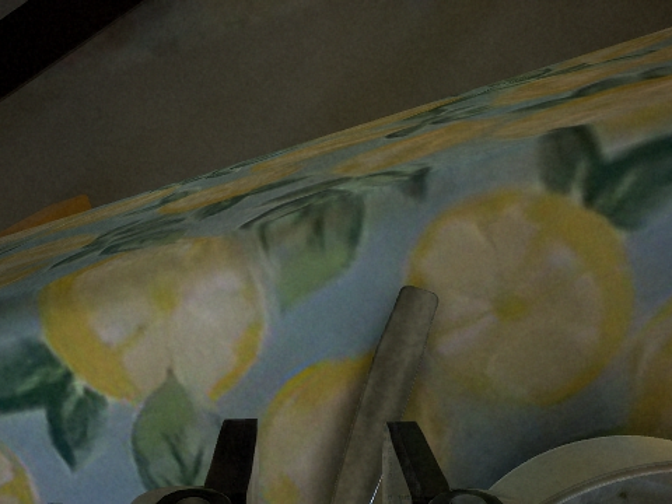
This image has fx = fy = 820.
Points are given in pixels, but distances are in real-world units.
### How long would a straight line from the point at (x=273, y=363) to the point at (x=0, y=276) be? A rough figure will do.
14 cm

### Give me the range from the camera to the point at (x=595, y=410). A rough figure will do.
29 cm

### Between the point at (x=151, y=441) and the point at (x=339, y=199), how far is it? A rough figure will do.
11 cm

